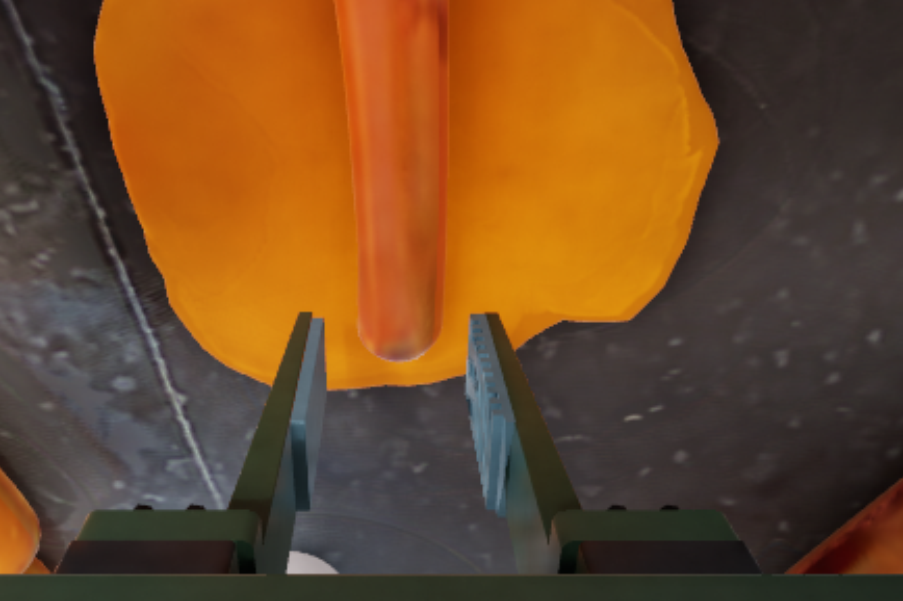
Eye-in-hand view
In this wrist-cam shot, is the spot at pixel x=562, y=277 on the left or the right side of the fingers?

right

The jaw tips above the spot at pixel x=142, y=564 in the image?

yes

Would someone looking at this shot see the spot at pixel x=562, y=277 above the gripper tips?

yes

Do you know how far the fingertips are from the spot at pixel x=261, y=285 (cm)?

5.1

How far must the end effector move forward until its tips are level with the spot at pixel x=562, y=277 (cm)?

2.5

